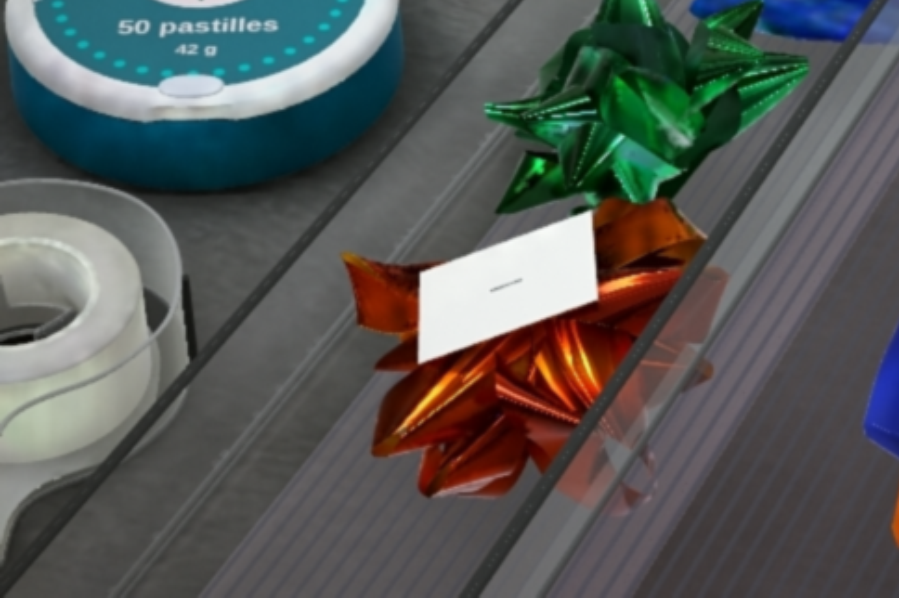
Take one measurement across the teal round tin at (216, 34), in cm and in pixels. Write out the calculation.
True span ≈ 7.6 cm
Endpoints: (9, 54), (400, 18)
Span in pixels = √((400 - 9)² + (54 - 18)²) = 393 px
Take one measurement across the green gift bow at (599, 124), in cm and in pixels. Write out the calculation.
True span ≈ 5.7 cm
Endpoints: (504, 213), (727, 7)
Span in pixels = √((727 - 504)² + (213 - 7)²) = 304 px
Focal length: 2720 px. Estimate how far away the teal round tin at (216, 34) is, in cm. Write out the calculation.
Distance from the camera = focal length · true span / span in pixels = 2720 · 7.6 / 393 = 52.6 cm
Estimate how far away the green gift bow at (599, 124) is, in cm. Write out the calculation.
Distance from the camera = focal length · true span / span in pixels = 2720 · 5.7 / 304 = 51.0 cm
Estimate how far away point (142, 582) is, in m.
0.451
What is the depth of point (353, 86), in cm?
53.4
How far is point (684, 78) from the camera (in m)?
0.518
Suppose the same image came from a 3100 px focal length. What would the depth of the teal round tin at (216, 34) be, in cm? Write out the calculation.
Distance from the camera = focal length · true span / span in pixels = 3100 · 7.6 / 393 = 59.9 cm
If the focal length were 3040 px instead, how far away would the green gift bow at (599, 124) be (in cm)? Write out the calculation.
Distance from the camera = focal length · true span / span in pixels = 3040 · 5.7 / 304 = 57.0 cm
